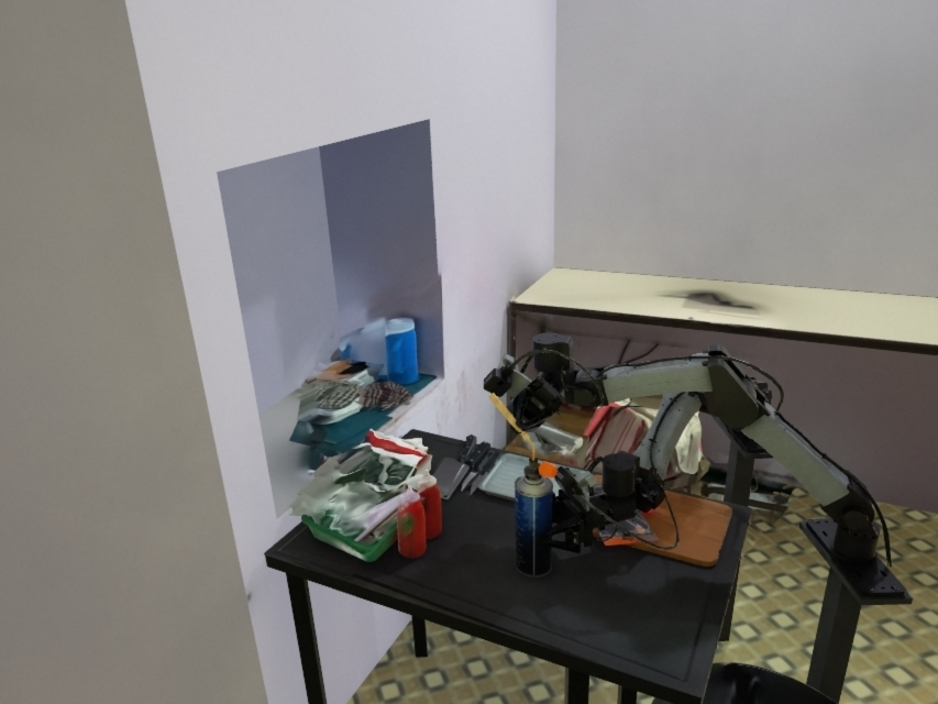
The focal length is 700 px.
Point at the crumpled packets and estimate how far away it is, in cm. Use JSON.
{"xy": [357, 496], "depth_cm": 142.4}
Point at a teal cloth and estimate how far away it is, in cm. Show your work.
Pixel: (341, 442)
Endpoints: (292, 441), (380, 427)
Span in pixels = sqrt((380 - 292)**2 + (441 - 427)**2) = 89 px
Actual span ~ 22.5 cm
Depth = focal length * actual span / span in pixels = 700 * 22.5 / 89 = 177.0 cm
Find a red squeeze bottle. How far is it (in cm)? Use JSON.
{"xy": [415, 530], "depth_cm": 134.4}
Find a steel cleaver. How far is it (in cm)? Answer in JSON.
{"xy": [451, 473], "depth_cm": 162.1}
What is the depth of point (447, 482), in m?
1.590
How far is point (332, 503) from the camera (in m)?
1.437
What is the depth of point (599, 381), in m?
1.288
